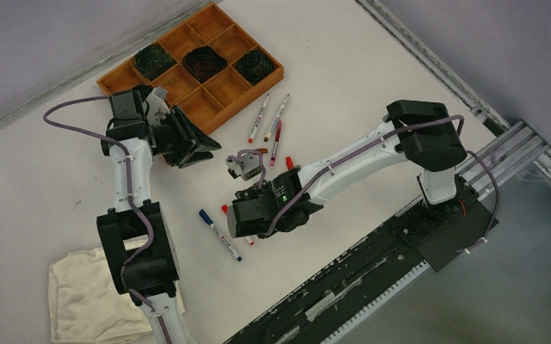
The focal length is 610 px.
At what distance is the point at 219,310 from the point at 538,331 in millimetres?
628

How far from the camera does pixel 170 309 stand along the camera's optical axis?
3.027ft

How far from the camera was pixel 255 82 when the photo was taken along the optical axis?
140.1 centimetres

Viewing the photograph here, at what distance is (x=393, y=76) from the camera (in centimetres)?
144.8

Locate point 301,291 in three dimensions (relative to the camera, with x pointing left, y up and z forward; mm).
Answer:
(-53, -242, 1228)

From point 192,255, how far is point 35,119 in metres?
0.507

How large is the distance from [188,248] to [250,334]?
22.3 centimetres

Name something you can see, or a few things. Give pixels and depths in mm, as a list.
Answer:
- white pen (225, 243): 1263 mm
- red pen (278, 129): 1377 mm

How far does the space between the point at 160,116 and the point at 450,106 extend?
26.50 inches

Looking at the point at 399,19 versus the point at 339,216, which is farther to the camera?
the point at 399,19

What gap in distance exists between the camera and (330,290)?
1228 millimetres

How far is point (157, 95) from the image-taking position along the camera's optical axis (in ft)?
3.902

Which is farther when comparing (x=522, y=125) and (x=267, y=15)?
(x=267, y=15)

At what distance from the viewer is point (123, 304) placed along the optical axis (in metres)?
1.204

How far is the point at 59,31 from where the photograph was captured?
1339mm

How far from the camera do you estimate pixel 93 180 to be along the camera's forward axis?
133.9 centimetres

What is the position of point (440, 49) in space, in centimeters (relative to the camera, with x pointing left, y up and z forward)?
(-40.8, 30.4, 149.9)

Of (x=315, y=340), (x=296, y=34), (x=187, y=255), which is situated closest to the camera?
(x=315, y=340)
